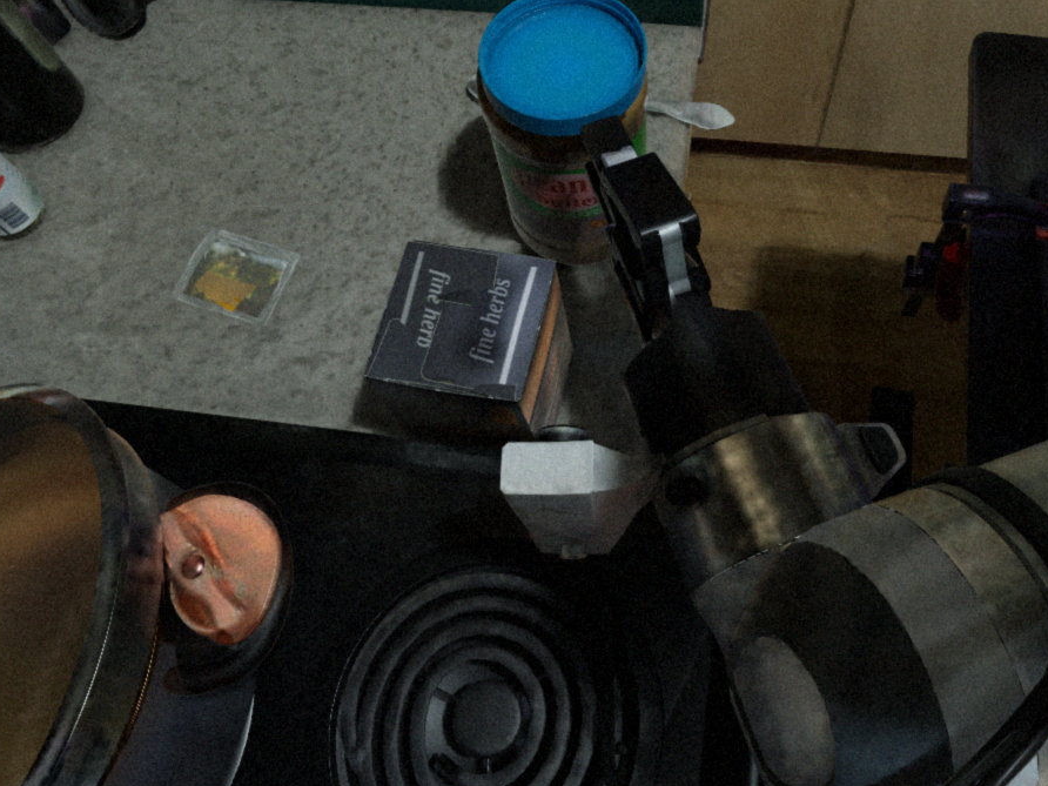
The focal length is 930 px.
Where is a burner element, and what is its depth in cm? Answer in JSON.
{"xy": [491, 712], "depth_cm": 49.0}
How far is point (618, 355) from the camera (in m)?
0.640
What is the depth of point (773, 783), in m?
0.306
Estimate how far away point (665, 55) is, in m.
0.758
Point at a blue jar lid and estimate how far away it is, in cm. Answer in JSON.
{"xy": [577, 52], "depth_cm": 53.3}
